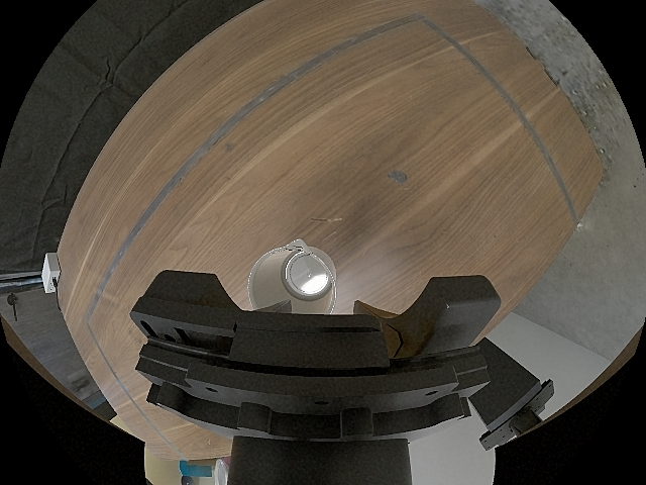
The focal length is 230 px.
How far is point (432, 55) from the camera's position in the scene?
0.249 meters

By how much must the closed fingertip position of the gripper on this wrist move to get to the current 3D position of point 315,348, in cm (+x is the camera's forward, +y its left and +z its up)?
(-12.4, 0.1, 2.6)

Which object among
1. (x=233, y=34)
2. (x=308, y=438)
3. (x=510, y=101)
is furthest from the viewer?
(x=233, y=34)

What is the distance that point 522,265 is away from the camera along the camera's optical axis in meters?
0.248

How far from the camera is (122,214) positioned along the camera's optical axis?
31.3 centimetres

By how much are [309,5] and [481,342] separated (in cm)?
88.8

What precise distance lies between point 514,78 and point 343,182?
15.58 inches

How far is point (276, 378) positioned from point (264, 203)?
0.882 feet

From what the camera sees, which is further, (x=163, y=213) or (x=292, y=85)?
(x=163, y=213)

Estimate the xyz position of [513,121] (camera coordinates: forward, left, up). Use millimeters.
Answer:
(239, -306, 194)

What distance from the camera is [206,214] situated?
29.2cm

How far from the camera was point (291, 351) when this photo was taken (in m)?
0.038

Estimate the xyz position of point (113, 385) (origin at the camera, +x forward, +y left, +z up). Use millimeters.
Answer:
(348, 580, -395)

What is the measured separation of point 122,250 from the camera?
315 mm

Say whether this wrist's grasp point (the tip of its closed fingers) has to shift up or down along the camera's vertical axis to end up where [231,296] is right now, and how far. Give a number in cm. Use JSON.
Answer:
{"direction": "down", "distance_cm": 2.9}

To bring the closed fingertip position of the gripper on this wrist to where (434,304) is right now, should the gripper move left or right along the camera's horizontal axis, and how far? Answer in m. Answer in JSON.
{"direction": "right", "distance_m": 0.028}

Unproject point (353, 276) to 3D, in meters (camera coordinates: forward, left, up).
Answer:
(0.274, -0.037, -0.041)

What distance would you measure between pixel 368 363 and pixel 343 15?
477mm

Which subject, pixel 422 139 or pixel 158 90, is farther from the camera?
pixel 158 90

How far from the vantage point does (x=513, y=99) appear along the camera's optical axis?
0.774ft

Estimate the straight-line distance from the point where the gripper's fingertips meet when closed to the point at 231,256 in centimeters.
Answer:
17.8

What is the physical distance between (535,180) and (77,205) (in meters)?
0.978

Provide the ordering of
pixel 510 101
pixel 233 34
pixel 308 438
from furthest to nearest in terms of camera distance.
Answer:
1. pixel 233 34
2. pixel 510 101
3. pixel 308 438

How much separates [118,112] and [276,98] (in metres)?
0.468

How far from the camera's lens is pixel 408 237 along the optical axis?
0.266m

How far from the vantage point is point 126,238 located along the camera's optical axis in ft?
1.027

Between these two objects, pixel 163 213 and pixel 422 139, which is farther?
pixel 163 213
